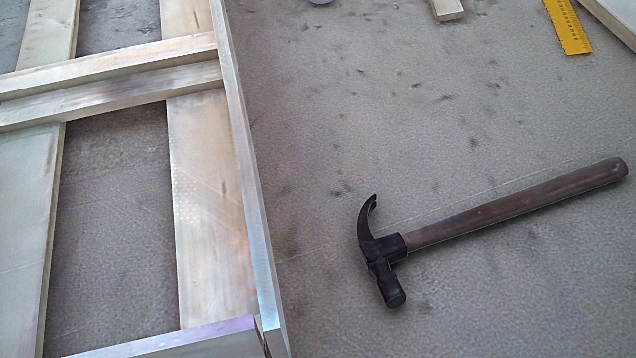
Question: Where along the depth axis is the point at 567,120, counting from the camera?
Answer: 850 mm

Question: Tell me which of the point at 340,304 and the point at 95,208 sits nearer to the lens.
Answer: the point at 340,304

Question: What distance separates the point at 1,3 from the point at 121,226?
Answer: 609 mm

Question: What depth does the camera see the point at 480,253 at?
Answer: 732 mm

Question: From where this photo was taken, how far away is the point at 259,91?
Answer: 938 mm

